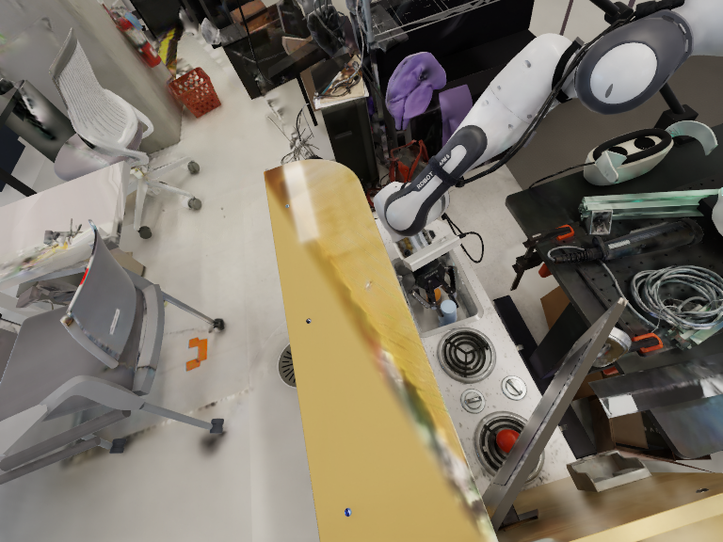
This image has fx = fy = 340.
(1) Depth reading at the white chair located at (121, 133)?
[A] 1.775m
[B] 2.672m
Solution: A
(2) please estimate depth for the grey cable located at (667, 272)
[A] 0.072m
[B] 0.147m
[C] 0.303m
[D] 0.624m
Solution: D
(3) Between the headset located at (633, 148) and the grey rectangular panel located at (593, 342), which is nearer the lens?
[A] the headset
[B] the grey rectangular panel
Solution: B
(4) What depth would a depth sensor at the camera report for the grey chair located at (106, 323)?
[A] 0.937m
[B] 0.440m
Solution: A
